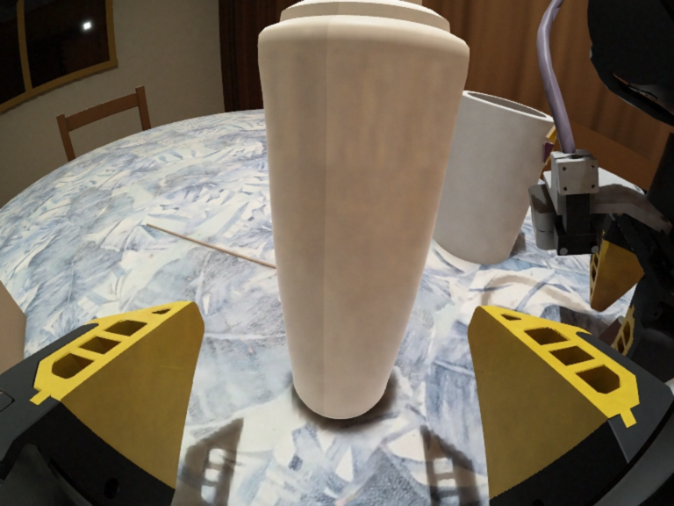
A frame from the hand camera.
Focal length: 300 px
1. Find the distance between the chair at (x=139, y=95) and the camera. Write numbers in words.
ninety centimetres
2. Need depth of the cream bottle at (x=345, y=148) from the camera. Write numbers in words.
six centimetres
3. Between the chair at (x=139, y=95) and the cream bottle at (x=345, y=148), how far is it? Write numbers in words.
one hundred thirty-one centimetres
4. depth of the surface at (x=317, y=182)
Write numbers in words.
seven centimetres
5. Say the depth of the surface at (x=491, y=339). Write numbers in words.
eight centimetres
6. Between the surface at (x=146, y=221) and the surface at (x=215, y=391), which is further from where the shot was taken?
the surface at (x=146, y=221)
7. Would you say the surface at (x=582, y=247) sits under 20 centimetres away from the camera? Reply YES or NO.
YES
